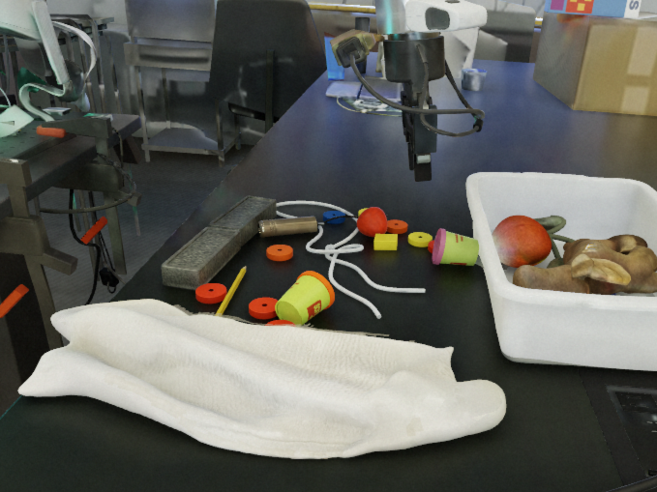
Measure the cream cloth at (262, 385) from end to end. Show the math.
True span ≈ 41.3 cm
Edges: (45, 352), (500, 421)
Span in the image = √((500 - 45)² + (421 - 352)²) = 460 px
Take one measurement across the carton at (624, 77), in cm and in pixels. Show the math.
True span ≈ 26.8 cm
Edges: (622, 113), (629, 18)
Span in the image = √((629 - 622)² + (113 - 18)²) = 95 px
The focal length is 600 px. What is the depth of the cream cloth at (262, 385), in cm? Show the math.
Depth = focal length × true span / span in the image = 600 × 41.3 / 460 = 53.9 cm
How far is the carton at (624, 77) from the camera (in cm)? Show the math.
Depth = focal length × true span / span in the image = 600 × 26.8 / 95 = 169.3 cm
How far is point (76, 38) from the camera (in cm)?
200.5
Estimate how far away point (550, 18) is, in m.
2.110
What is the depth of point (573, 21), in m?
1.861
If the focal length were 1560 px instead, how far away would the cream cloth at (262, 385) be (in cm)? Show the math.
Depth = focal length × true span / span in the image = 1560 × 41.3 / 460 = 140.1 cm
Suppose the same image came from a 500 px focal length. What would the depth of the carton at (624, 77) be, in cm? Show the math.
Depth = focal length × true span / span in the image = 500 × 26.8 / 95 = 141.1 cm
